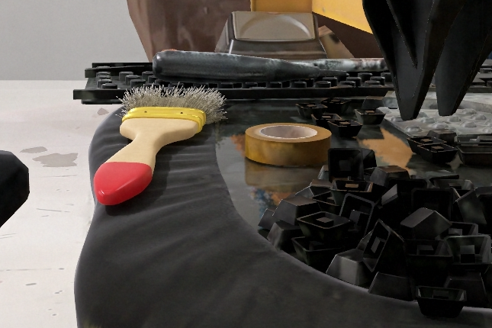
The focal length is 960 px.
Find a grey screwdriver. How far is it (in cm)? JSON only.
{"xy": [250, 66], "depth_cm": 75.0}
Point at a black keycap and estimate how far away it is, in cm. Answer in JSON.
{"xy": [429, 152], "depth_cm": 55.7}
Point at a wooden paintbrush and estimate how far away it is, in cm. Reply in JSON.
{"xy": [149, 118], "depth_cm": 62.3}
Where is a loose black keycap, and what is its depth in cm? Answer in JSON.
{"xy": [332, 104], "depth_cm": 69.3}
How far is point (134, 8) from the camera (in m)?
2.273
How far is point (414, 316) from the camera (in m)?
0.353
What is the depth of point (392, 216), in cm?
41.8
